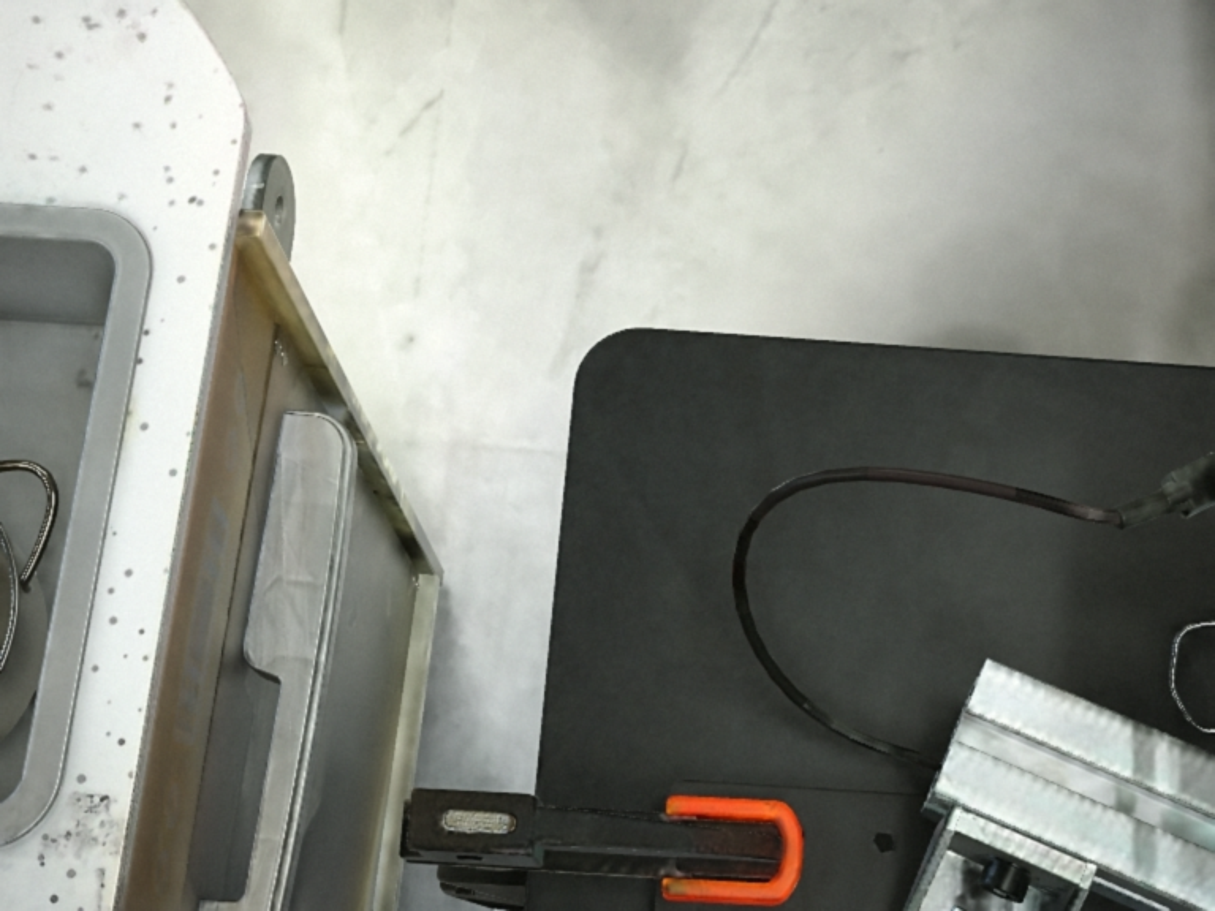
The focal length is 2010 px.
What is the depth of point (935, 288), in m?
1.386
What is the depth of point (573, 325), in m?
1.392
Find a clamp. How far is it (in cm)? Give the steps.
Position in the image: (562, 840)
Edges: (400, 847), (802, 859)
Size in pixels = √((802 − 400)² + (859 − 847)²) = 402 px
Physical size ≈ 10.9 cm
Distance from the camera = focal length × physical size / size in pixels = 2010 × 10.9 / 402 = 54.5 cm
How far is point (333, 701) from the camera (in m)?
1.076
